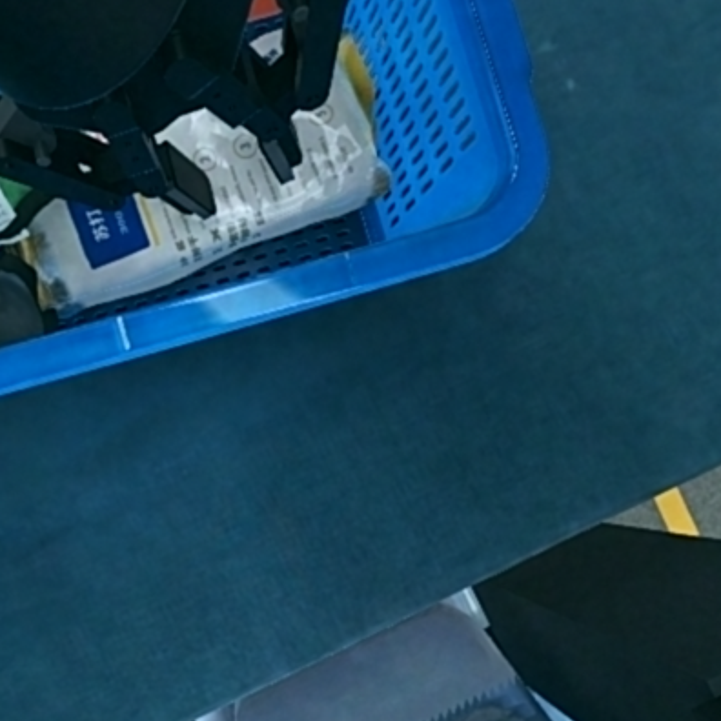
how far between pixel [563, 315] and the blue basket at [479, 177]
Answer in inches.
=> 5.0 in
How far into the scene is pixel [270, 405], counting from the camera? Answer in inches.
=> 12.2 in
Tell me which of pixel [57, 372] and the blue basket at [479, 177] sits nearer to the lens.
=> pixel [57, 372]
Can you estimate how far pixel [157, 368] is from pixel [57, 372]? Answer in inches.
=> 4.4 in
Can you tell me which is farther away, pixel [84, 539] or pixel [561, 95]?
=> pixel [561, 95]
